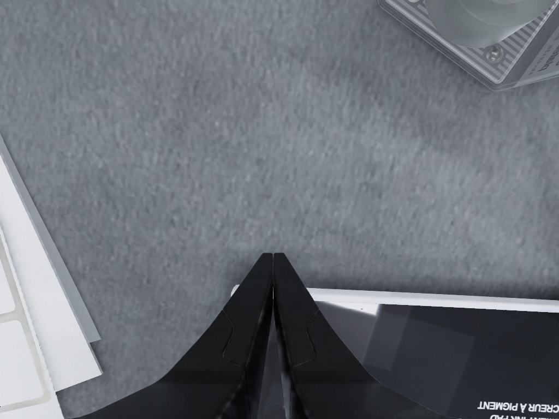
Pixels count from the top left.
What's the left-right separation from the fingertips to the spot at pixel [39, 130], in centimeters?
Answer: Left: 12.6 cm
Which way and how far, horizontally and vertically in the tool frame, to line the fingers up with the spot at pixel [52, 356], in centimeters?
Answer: Left: 12.4 cm and down: 7.5 cm
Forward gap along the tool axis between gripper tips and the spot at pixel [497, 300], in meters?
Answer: 0.014 m
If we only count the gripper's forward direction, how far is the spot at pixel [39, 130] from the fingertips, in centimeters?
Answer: 6.3 cm
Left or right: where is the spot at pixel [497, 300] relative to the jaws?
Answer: Right
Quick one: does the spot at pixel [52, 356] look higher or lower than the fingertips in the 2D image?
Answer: Lower
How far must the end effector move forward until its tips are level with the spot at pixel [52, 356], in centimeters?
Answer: 0.7 cm
